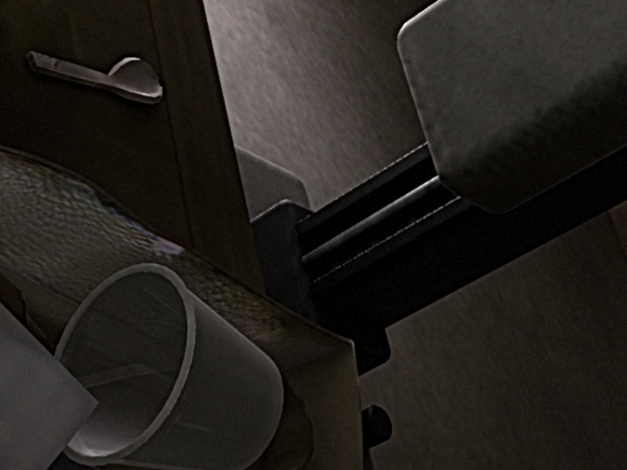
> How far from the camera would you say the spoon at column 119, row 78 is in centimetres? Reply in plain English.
The distance between the lens and the spoon at column 119, row 78 is 67.3 cm.
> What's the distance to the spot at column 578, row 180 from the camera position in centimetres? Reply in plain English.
The distance between the lens and the spot at column 578, row 180 is 90.8 cm.
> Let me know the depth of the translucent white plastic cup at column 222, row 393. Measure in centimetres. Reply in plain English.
From where the picture was taken, the translucent white plastic cup at column 222, row 393 is about 43.9 cm away.
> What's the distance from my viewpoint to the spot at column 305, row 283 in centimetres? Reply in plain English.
The z-distance from the camera to the spot at column 305, row 283 is 103.1 cm.
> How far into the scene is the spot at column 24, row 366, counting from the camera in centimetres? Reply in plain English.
In this image, the depth of the spot at column 24, row 366 is roughly 42.8 cm.
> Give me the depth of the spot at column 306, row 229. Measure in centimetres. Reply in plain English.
From where the picture was taken, the spot at column 306, row 229 is about 104.5 cm away.
